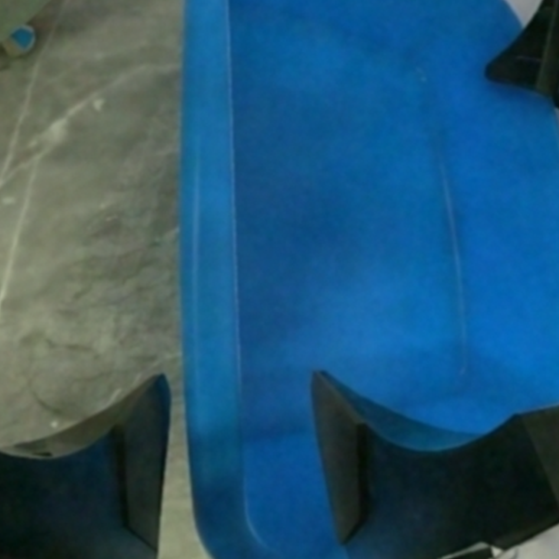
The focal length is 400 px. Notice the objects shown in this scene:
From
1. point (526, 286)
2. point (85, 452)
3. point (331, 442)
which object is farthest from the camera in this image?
point (526, 286)

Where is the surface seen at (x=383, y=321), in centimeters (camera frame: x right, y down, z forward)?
(8.2, 3.2, 30.8)

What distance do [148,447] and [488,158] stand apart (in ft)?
1.15

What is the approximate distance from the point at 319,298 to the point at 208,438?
0.592 feet

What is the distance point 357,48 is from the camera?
13.31 inches

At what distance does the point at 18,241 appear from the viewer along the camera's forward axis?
20.2 cm

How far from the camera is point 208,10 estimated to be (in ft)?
0.43

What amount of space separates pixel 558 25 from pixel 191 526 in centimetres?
42.4

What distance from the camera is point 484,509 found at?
0.04m

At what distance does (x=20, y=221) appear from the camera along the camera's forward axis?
203 mm

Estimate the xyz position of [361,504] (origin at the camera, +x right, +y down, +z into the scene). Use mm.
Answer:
(20, 53, 84)

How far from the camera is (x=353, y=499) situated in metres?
0.09

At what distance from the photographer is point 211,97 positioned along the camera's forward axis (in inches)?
5.04

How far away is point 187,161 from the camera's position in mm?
124

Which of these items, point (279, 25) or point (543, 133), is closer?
point (543, 133)

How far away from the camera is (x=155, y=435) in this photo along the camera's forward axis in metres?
0.12

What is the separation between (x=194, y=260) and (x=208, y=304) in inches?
0.55

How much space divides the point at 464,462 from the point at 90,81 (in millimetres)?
288

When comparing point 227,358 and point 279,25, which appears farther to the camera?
point 279,25

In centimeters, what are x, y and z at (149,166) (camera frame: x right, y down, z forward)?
(-8.3, -7.3, 24.3)

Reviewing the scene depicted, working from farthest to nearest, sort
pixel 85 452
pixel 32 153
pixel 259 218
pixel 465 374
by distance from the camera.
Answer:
pixel 465 374, pixel 259 218, pixel 32 153, pixel 85 452

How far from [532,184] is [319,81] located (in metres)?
0.20

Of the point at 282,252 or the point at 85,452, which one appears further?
the point at 282,252
